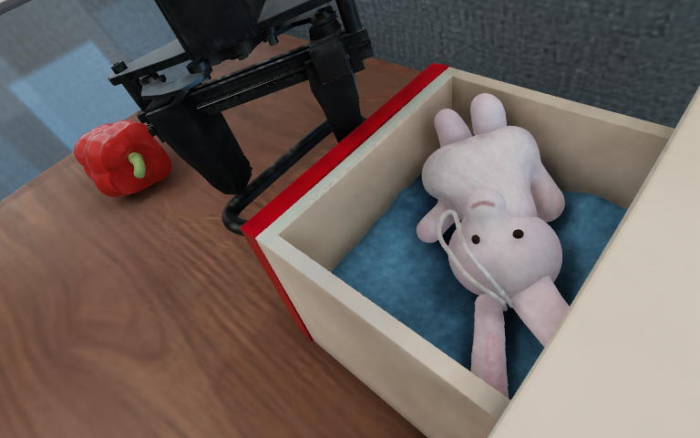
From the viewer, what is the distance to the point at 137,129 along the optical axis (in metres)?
0.274

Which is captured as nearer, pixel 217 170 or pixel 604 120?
pixel 604 120

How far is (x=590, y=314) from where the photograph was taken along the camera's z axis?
8.5cm

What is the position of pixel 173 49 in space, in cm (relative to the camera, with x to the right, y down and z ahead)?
(-6.7, -6.5, 15.5)

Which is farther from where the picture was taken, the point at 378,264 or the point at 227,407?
the point at 227,407

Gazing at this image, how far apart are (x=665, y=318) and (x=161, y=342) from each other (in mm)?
216

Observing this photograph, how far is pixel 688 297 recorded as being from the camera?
8.4 cm

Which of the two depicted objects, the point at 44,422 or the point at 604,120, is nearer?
the point at 604,120

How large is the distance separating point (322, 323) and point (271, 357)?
59mm

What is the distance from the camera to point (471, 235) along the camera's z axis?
140mm

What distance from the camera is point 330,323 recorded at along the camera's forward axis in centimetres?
14.5

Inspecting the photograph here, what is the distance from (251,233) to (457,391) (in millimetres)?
81

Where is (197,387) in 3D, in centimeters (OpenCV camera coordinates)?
(-7.4, 8.1, 19.7)

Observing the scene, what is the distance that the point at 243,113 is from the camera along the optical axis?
1.109 ft

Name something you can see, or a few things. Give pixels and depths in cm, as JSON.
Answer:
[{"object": "pink rabbit doll", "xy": [495, 220], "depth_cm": 13.7}, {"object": "red pepper", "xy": [118, 169], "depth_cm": 27.5}]

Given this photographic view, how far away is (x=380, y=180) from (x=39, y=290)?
230 millimetres

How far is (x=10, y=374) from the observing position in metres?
0.219

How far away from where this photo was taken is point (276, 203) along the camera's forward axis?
5.74 inches
